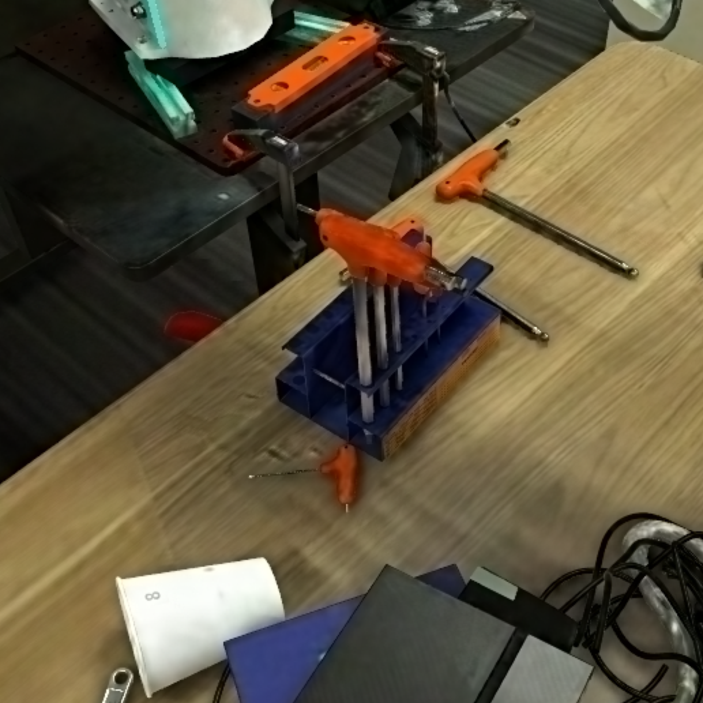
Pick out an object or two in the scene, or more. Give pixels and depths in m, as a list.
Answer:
- white paper cup (172, 617): 0.663 m

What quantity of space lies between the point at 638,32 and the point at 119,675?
0.564m

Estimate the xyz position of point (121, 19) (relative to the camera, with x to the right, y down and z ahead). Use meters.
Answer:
(-0.253, -0.366, 1.093)

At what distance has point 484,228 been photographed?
1046 mm

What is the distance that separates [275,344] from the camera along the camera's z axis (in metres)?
0.944

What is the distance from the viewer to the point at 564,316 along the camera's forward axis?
3.115ft

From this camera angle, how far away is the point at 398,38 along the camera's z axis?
114.7cm

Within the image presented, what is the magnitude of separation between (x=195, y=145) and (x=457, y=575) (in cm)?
56.6

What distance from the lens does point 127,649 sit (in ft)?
2.399

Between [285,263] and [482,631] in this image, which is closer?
[482,631]

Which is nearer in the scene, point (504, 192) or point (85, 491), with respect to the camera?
point (85, 491)

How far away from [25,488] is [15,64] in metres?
0.575

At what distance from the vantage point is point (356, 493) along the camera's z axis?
81.9 centimetres

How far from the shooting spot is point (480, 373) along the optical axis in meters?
0.904

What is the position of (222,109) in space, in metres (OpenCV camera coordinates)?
(-0.139, -0.261, 1.064)

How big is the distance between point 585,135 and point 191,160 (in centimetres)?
46.6

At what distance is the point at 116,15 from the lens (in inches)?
43.30

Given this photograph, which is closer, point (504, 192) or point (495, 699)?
point (495, 699)
